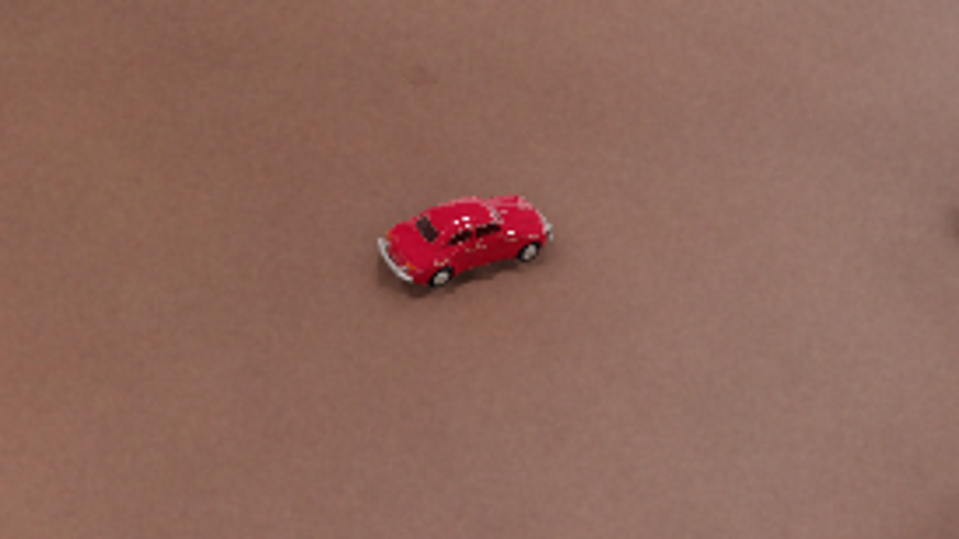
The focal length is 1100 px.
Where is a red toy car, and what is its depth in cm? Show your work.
Position in the image: (446, 225)
Endpoints: (453, 200), (473, 265)
Size in pixels = √((473 − 453)² + (265 − 200)²) = 68 px
True size ≈ 4.6 cm
Depth = focal length × true size / size in pixels = 1100 × 4.6 / 68 = 74.4 cm
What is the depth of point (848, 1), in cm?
113.4
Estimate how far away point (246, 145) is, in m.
0.803
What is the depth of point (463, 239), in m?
0.714
